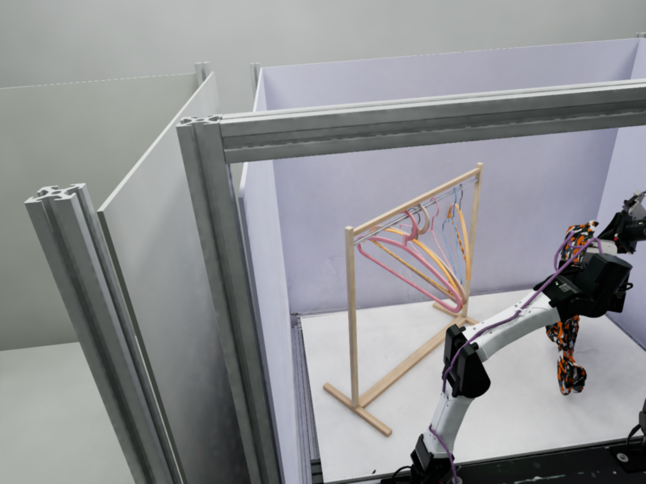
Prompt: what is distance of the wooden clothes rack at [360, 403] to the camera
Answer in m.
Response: 1.37m.

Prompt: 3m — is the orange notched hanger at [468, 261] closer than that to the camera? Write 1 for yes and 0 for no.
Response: 1

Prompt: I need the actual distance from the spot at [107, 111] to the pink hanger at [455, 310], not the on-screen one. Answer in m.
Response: 1.17m.

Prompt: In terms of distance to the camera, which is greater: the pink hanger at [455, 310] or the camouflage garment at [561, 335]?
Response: The camouflage garment.

